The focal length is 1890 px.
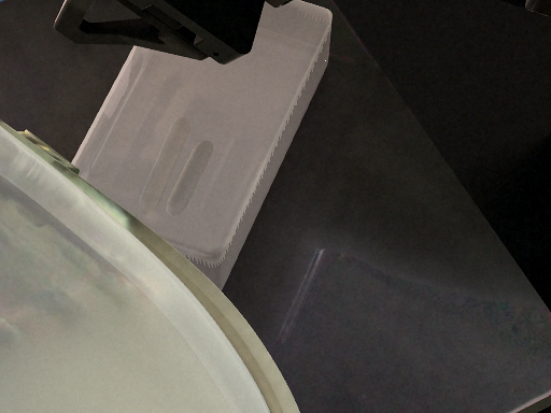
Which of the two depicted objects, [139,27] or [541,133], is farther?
[541,133]

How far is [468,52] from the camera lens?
1.585 m

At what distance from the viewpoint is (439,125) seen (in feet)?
5.077

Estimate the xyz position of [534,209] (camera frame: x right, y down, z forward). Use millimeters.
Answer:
(207, 2, 1510)

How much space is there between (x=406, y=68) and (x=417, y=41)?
0.029 m

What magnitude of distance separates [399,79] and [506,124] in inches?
3.79

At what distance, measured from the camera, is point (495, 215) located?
1.506m

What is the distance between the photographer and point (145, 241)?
0.794 metres

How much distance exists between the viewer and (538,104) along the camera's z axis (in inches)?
61.42

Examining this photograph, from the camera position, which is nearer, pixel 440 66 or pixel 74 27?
pixel 74 27

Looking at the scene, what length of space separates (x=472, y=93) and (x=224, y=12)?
2.700ft

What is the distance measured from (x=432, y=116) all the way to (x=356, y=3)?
0.418 ft

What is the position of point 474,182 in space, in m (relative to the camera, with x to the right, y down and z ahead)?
(0.160, -0.019, 1.521)

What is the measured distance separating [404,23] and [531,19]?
4.26 inches

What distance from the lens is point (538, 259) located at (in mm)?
1487

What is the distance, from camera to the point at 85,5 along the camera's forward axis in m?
0.798

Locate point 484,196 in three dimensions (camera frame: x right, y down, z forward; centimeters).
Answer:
(16.8, -0.8, 151.5)

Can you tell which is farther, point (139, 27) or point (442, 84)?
point (442, 84)

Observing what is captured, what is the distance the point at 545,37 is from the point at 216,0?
2.861ft

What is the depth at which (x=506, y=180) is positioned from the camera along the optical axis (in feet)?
4.997

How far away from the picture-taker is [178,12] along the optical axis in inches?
29.40
